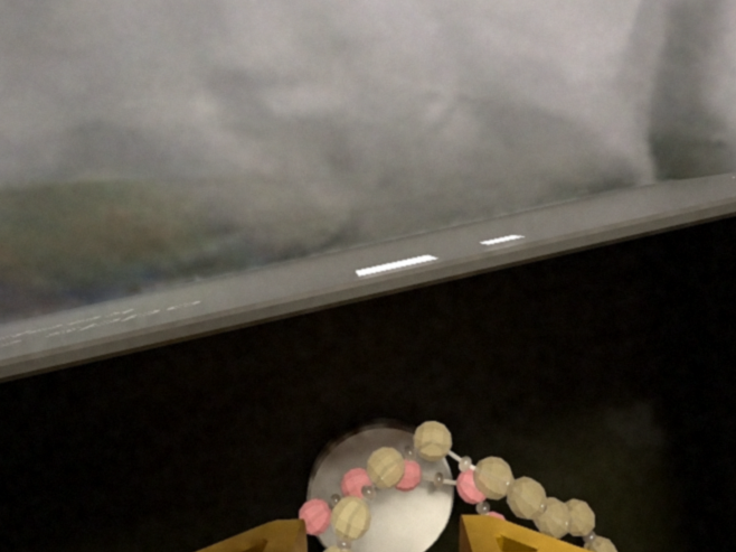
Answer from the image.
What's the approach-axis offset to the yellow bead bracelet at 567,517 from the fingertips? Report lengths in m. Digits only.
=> 0.022
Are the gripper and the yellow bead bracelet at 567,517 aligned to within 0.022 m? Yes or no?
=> no
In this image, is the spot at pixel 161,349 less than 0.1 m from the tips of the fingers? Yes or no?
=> yes
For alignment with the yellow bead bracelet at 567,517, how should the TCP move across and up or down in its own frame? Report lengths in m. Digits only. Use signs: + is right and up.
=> [0.037, -0.018]
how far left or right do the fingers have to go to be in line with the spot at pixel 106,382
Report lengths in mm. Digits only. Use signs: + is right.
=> -58
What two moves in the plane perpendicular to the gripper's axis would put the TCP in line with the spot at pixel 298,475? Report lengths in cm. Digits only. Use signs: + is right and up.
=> [-1.9, -1.6]
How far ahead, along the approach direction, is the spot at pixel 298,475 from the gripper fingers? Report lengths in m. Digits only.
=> 0.033
